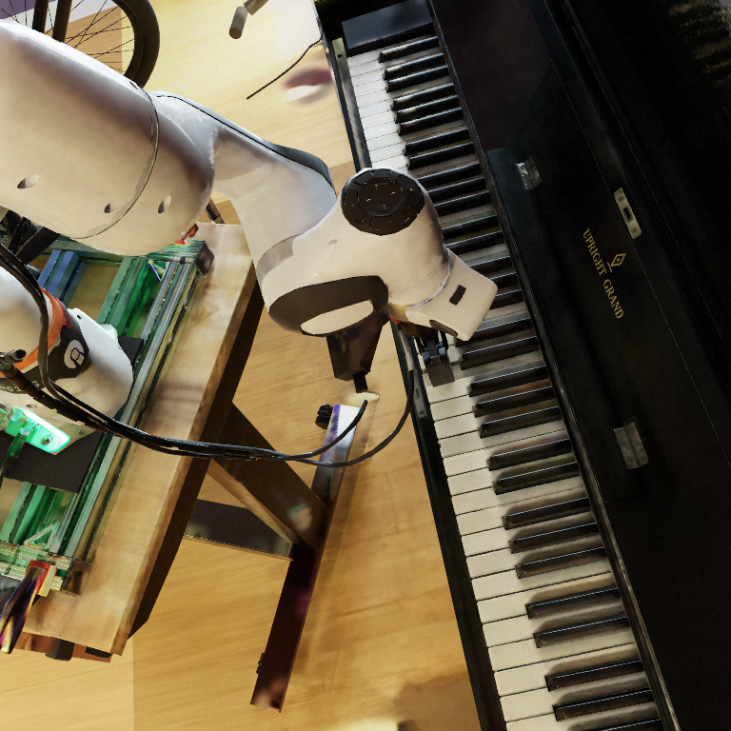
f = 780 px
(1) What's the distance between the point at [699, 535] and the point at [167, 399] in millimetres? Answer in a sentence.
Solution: From the point at [699, 535] to the point at [167, 399] it is 670 millimetres.
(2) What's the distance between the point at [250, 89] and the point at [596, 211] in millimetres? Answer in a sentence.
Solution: From the point at [250, 89] to the point at [596, 211] it is 1841 millimetres.
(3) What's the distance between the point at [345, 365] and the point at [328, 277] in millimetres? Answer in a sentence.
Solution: From the point at [345, 365] to the point at [328, 277] it is 143 millimetres.
